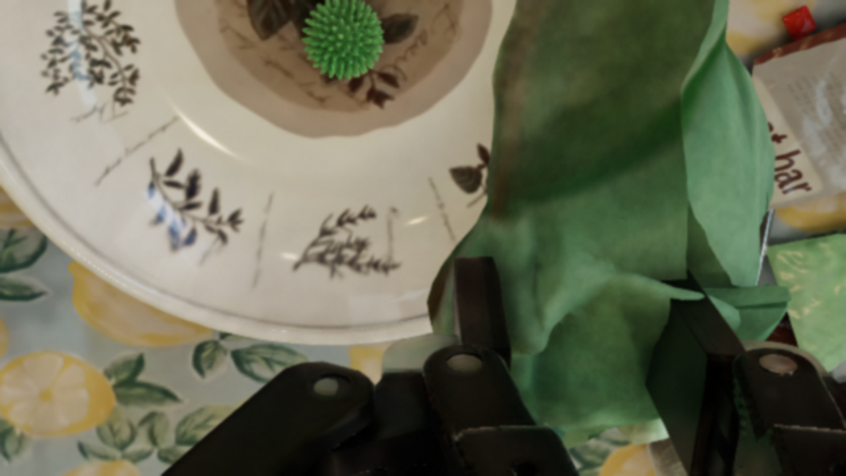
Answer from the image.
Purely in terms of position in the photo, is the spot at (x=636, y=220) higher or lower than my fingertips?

Higher.

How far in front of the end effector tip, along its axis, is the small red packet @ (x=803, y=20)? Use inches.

About 13 in.

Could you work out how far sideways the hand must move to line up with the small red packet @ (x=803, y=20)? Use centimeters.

18 cm to the right.

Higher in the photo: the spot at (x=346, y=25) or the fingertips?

The spot at (x=346, y=25).

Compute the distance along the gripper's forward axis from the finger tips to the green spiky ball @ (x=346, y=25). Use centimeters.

About 28 cm.

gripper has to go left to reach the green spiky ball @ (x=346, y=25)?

Yes.

